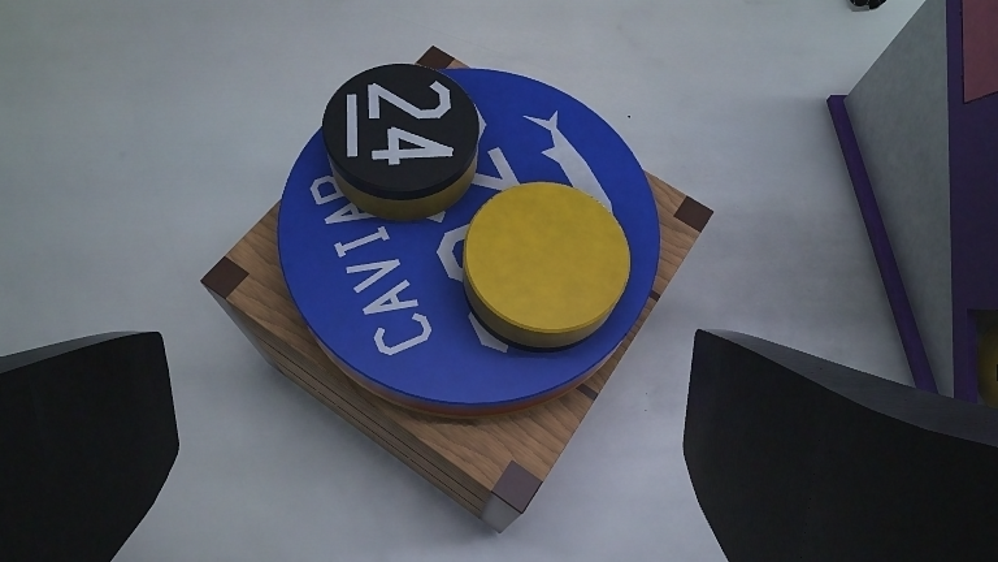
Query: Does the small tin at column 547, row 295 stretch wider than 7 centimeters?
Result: Nope.
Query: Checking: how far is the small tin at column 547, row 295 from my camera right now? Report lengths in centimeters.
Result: 19.3 centimeters.
